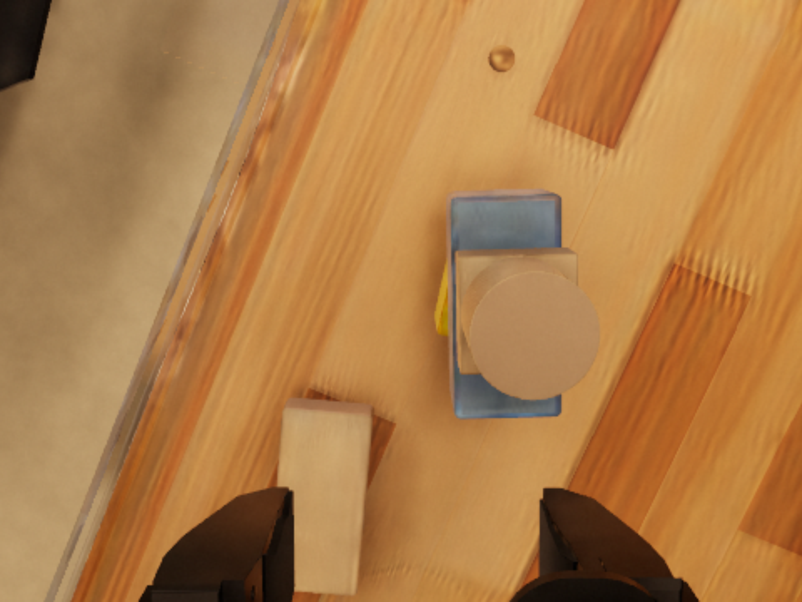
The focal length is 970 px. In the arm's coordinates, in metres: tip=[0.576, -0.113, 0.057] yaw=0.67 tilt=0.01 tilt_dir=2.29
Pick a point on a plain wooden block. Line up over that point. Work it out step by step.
Plain wooden block: at (336, 459)
Where the gripper would land: (410, 390)
Offset right in the image ~ -0.023 m
Offset up in the image ~ -0.018 m
Image right, in the arm's axes = (cos(yaw), sin(yaw)) = (cos(0.67), sin(0.67)) = (0.784, 0.621)
Image up, in the arm's axes = (-sin(yaw), cos(yaw)) = (-0.621, 0.784)
Move = offset right * image right + offset up * image up = -0.023 * (0.784, 0.621) + (-0.018) * (-0.621, 0.784) = (-0.007, -0.028) m
Goal = tip + move = (0.576, -0.113) + (-0.007, -0.028) = (0.569, -0.141) m
Length of the move = sqrt((-0.007)**2 + (-0.028)**2) = 0.029 m
Lined up before moving (within 0.02 m)? 0.029 >= 0.02, so no
